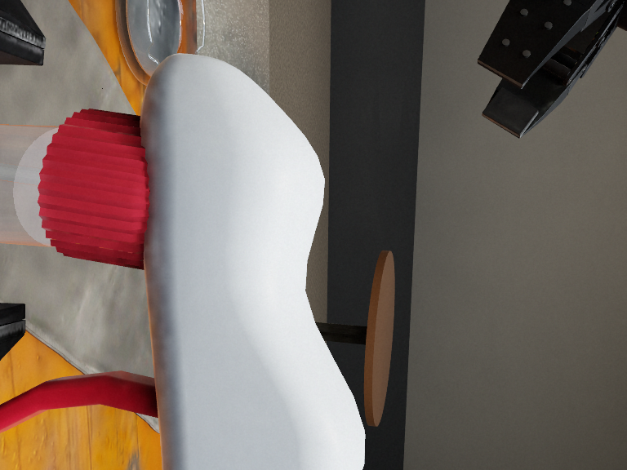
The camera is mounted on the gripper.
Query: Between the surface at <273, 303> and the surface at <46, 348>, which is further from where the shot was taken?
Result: The surface at <46, 348>
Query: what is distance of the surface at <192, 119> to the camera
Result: 12.6 cm
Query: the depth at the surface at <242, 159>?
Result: 12.3 cm
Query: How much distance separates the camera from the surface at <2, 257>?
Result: 38.5 cm
